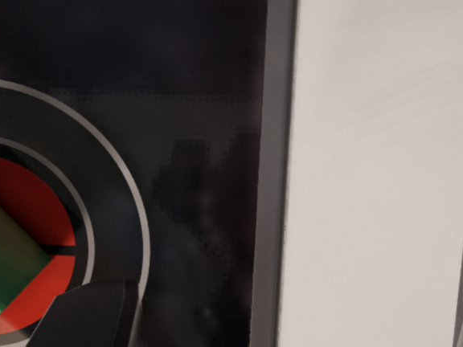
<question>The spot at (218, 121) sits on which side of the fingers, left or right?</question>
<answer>left</answer>
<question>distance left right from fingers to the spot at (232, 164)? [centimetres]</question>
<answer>1.6 centimetres to the left</answer>
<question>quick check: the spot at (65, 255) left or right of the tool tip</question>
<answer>left</answer>
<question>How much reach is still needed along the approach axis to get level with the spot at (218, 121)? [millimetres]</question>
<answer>78 millimetres</answer>
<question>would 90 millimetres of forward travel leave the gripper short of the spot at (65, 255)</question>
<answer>nope</answer>
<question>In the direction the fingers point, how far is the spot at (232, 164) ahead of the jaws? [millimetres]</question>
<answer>73 millimetres</answer>
